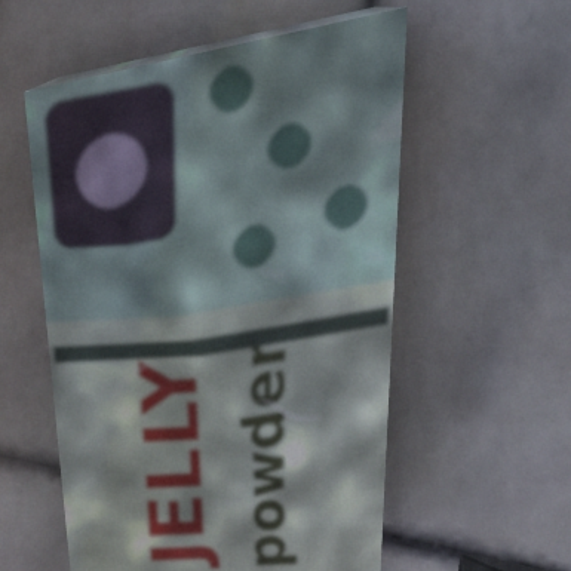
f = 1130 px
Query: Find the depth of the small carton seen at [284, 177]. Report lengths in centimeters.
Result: 20 centimeters.
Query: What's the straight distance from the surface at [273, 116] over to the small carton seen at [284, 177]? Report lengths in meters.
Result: 0.01 meters.
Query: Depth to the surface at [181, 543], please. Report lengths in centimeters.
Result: 21 centimeters.
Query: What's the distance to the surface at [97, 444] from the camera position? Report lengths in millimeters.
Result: 206 millimeters.
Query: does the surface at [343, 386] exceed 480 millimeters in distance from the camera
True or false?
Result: False.
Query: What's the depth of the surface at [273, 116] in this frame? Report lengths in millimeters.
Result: 194 millimeters.
